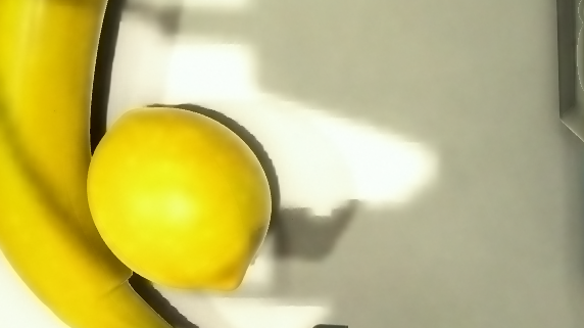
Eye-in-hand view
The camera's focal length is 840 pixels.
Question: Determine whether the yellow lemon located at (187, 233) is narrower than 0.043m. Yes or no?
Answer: No

